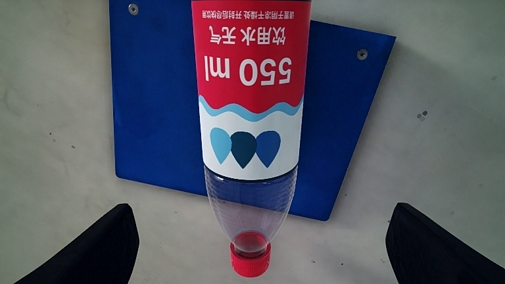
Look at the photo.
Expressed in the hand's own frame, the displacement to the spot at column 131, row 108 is 0.096 m left, 0.005 m up and 0.120 m forward.
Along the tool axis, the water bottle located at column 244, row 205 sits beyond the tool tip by 0.047 m.
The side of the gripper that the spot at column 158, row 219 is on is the left.
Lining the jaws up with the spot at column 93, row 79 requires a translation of 0.133 m left and 0.021 m up.
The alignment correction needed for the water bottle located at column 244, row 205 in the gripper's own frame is 0.008 m left and 0.029 m down.
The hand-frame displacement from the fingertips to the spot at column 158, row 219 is 0.095 m left, 0.112 m down and 0.126 m forward.
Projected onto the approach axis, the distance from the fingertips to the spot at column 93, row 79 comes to 0.142 m.
